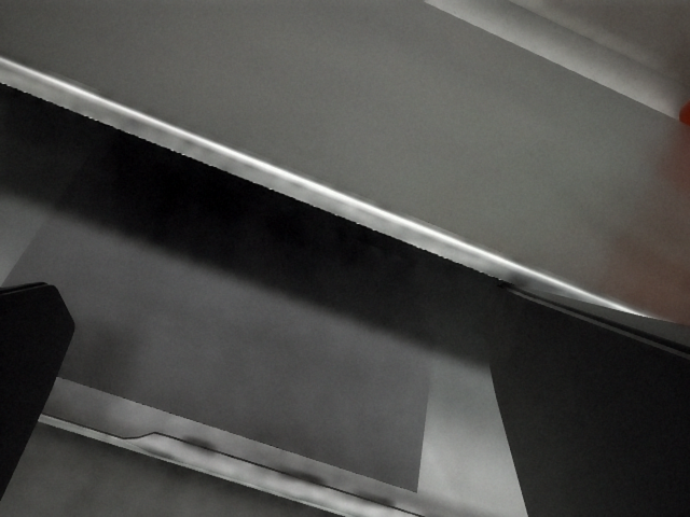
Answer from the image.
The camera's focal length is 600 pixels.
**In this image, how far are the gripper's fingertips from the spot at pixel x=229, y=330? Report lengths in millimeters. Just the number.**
63

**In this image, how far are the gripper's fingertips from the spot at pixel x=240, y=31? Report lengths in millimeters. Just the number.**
62

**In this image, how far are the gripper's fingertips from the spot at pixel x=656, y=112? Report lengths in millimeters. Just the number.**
266

